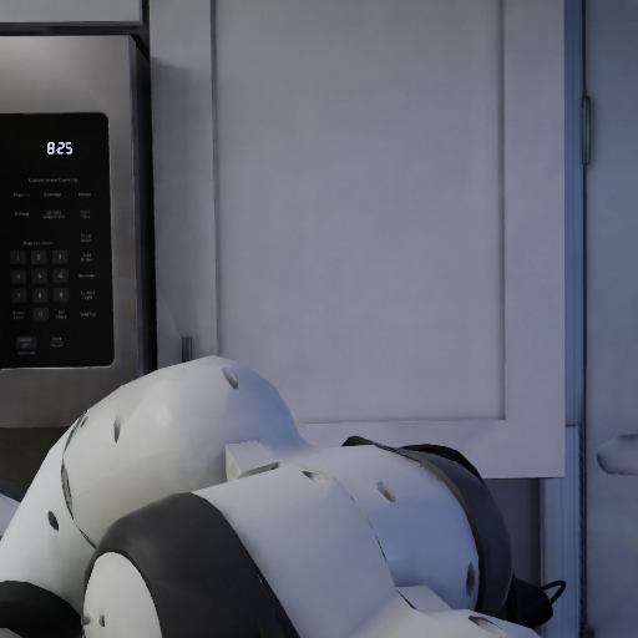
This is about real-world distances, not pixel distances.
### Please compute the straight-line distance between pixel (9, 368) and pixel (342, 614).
69.9 centimetres

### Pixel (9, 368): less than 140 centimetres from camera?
Yes

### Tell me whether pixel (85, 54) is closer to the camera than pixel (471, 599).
No

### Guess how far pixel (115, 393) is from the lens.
54.8 centimetres

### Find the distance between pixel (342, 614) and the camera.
39.6 centimetres

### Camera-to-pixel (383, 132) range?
108.4 centimetres

